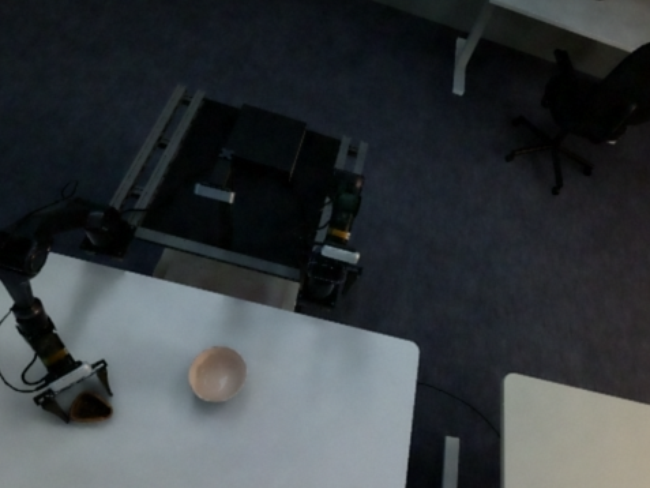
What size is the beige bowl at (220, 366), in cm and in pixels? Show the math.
Physical size ≈ 14.5 cm
Edges: (198, 354), (236, 393)
Apparent size = sqrt((236 - 198)^2 + (393 - 354)^2) = 54 px
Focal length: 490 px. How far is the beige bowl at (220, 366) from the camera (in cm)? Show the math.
Depth = focal length * physical size / apparent size = 490 * 14.5 / 54 = 131.6 cm
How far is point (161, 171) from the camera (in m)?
1.540
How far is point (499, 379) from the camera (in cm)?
239.2
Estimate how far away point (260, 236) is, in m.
1.545
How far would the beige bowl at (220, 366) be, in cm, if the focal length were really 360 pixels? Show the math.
Depth = focal length * physical size / apparent size = 360 * 14.5 / 54 = 96.7 cm
